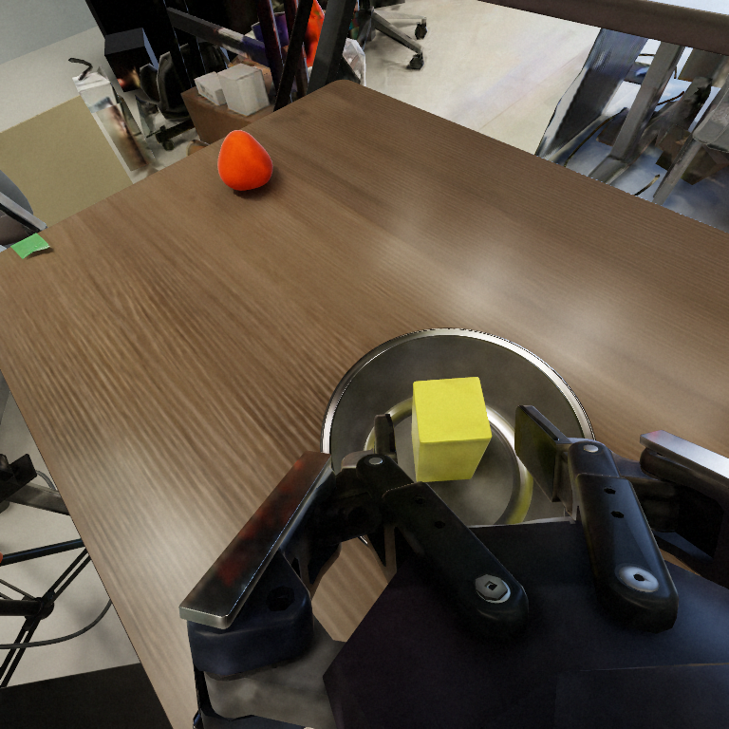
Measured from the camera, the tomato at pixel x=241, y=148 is 33.3 centimetres away.
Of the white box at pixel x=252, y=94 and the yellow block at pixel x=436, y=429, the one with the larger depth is the white box.
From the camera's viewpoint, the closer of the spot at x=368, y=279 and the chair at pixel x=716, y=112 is the spot at x=368, y=279.
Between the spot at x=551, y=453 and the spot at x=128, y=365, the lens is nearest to the spot at x=551, y=453.
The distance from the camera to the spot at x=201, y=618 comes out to 6.8 centimetres.
